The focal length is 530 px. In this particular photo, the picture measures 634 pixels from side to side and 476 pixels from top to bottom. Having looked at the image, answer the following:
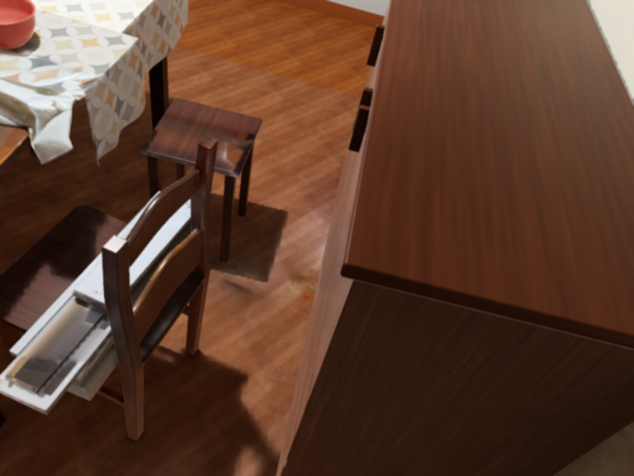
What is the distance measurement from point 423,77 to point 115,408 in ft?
4.335

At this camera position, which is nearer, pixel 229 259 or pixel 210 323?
pixel 210 323

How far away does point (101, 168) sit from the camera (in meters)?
2.279

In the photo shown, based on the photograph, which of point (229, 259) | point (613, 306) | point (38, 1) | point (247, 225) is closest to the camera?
point (613, 306)

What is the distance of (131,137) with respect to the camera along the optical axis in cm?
244.2

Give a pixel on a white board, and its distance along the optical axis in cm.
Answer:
(18, 347), 106.8 cm

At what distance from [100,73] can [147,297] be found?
0.652 metres

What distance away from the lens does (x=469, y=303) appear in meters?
0.615

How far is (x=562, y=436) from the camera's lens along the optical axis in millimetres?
850

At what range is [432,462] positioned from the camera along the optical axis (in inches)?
39.58

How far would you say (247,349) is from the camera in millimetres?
1820

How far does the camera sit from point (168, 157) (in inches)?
66.75

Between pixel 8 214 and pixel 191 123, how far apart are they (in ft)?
2.730

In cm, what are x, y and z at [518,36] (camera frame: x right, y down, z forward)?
(41.9, -41.9, 110.3)

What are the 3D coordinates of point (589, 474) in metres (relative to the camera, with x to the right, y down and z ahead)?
(0.452, 0.393, 0.880)

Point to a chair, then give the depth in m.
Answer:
[174,281], 1.255 m

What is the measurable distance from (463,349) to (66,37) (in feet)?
4.497

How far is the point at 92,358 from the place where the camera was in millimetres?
1097

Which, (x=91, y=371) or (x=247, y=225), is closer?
(x=91, y=371)
